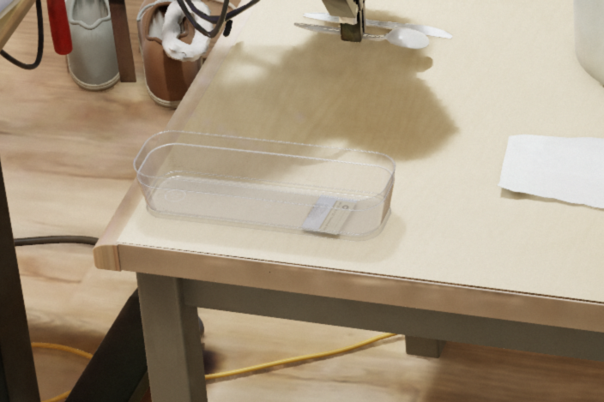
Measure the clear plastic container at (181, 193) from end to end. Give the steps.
Physical size: about 26.1 cm
Edge pixels: (134, 169), (391, 199)
Size in the image = sqrt((391 - 134)^2 + (199 - 169)^2) = 259 px
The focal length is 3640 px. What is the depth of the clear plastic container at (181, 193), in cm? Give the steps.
Distance = focal length * physical size / size in the image = 3640 * 26.1 / 259 = 366.8 cm
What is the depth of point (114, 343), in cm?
448.6
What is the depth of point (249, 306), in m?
3.54
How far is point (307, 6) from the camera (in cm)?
379.9
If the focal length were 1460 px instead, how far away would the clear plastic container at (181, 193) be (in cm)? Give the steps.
Distance = focal length * physical size / size in the image = 1460 * 26.1 / 259 = 147.1 cm
